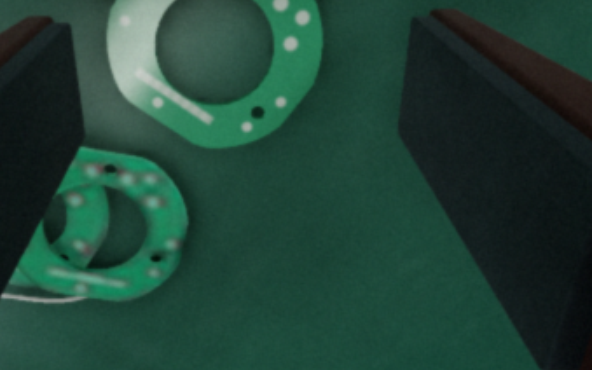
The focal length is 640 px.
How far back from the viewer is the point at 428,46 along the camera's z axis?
0.311 feet

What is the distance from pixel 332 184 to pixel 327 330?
0.143ft

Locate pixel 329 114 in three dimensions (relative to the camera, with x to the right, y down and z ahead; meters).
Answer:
(0.007, -0.015, 0.144)

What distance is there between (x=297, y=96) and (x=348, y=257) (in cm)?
4.5

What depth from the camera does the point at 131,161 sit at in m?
0.14

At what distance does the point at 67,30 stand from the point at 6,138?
34 mm

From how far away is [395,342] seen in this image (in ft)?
0.57

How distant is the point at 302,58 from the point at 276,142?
0.02 metres

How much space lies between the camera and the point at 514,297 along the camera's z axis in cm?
6.6

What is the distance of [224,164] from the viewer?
0.481ft

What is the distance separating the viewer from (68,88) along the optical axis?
9.7 cm

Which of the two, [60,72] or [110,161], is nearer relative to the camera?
[60,72]

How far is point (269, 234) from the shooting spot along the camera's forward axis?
15.6 cm

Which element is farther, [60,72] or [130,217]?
[130,217]

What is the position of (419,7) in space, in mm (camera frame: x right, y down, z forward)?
(24, -36, 135)

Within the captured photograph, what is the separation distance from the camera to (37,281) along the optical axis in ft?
0.49

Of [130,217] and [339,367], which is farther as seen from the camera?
[339,367]
